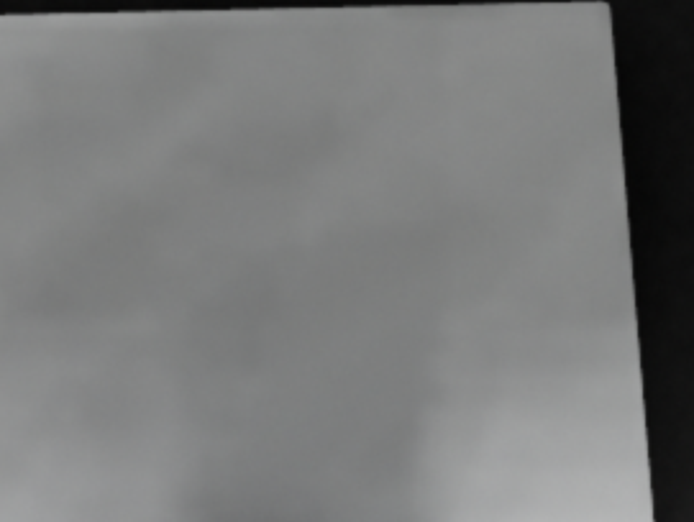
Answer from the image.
Question: What's the range from the camera to the spot at (x=98, y=111)?
Answer: ~117 mm.

Question: Tell me the distance from the viewpoint to the spot at (x=290, y=505).
Answer: ~107 mm.

Question: what depth is the spot at (x=19, y=180) at
Answer: ~114 mm.

Question: How far off is the spot at (x=282, y=420) from the spot at (x=290, y=505)?
Answer: ~8 mm.

